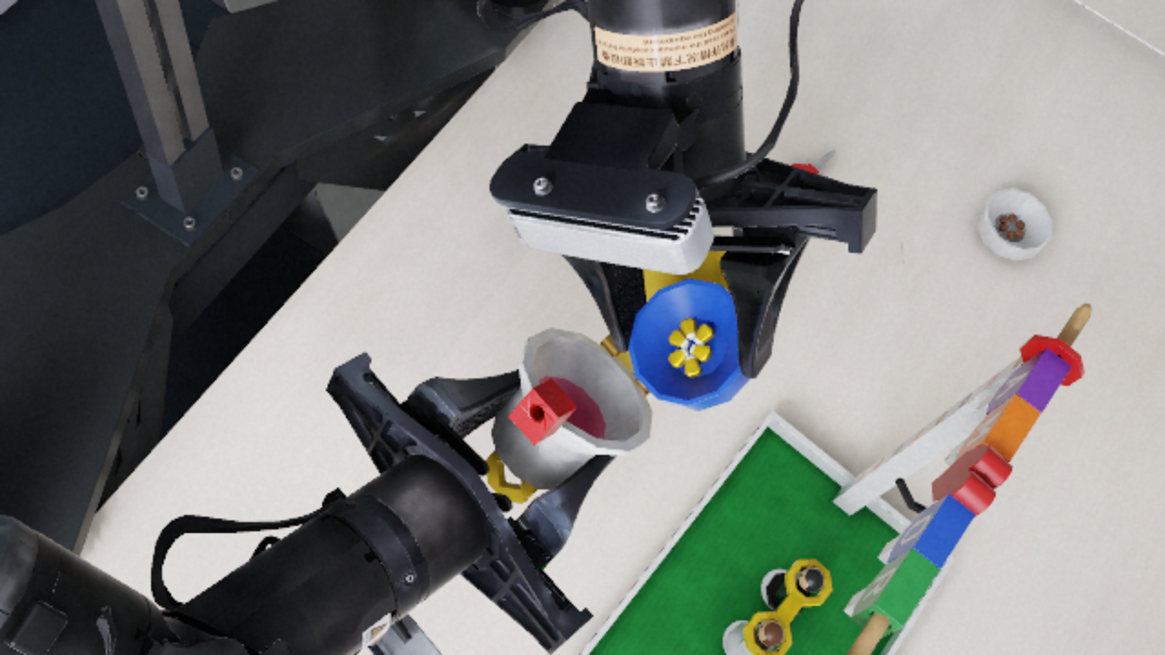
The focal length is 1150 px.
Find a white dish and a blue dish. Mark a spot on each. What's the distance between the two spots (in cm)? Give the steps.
White dish: at (996, 204), depth ≈ 94.8 cm
Blue dish: at (659, 317), depth ≈ 54.3 cm
Difference in the image plane ≈ 31.8 cm
Depth difference = 94.8 - 54.3 = 40.5 cm
Distance = √(difference in the image plane² + depth difference²) = √(31.8² + 40.5²) = 51.5 cm
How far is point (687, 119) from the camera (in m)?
0.431
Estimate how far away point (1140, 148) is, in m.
1.019
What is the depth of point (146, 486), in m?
0.749
